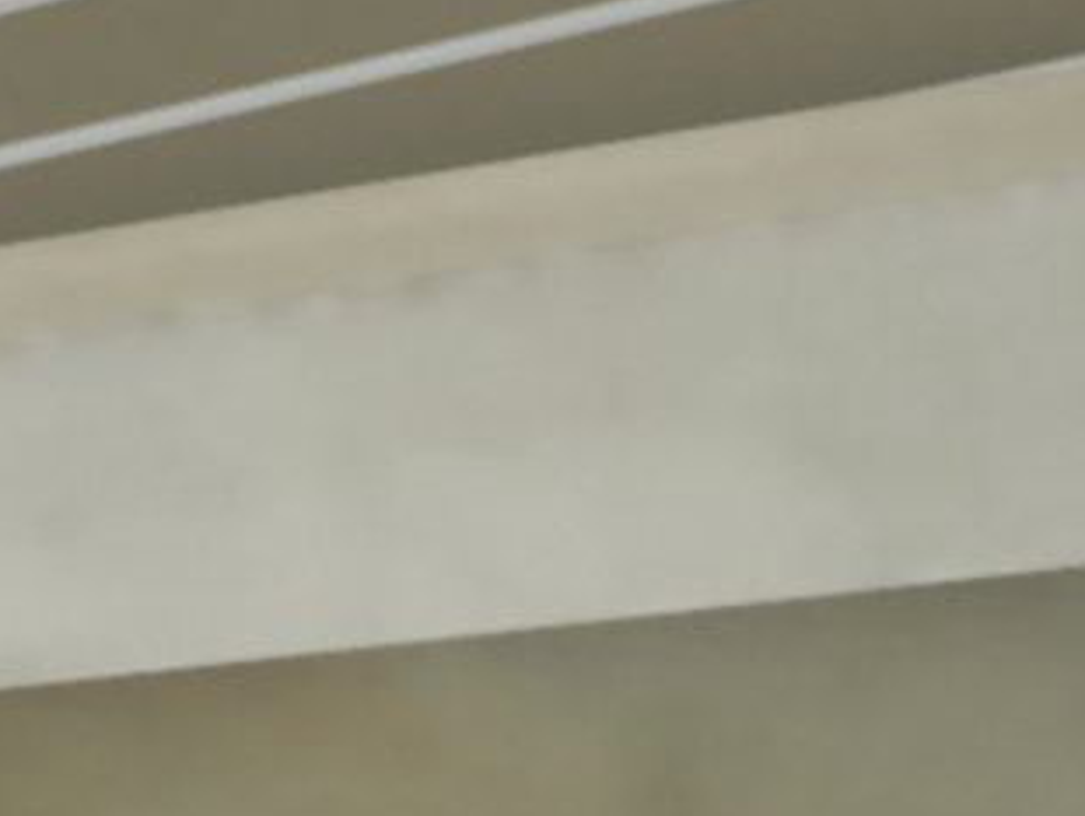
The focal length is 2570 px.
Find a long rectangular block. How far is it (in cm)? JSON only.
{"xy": [593, 418], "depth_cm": 15.4}
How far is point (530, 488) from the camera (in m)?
0.16
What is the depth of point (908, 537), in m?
0.16
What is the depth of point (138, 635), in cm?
17.1
